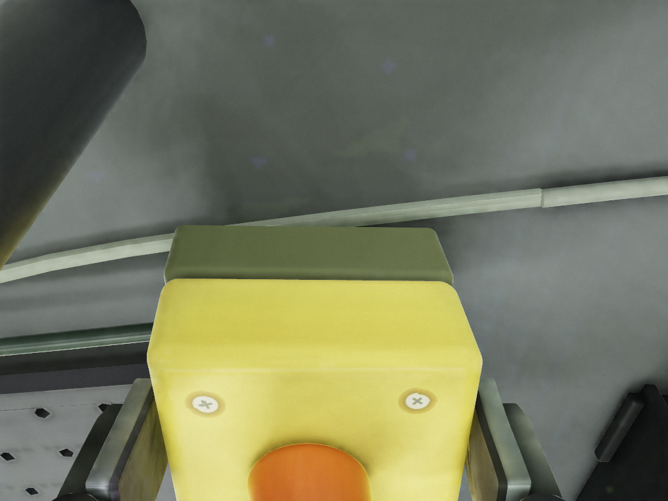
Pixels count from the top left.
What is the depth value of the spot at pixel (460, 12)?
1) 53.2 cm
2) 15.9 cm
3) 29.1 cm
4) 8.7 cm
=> 2
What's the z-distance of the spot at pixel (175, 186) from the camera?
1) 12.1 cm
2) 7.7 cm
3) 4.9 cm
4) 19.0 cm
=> 4
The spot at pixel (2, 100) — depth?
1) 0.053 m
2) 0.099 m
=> 2
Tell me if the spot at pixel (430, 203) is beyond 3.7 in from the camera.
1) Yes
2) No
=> 1
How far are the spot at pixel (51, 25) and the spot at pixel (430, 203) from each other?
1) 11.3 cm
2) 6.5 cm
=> 1
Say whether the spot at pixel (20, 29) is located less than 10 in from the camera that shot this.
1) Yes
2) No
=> 1
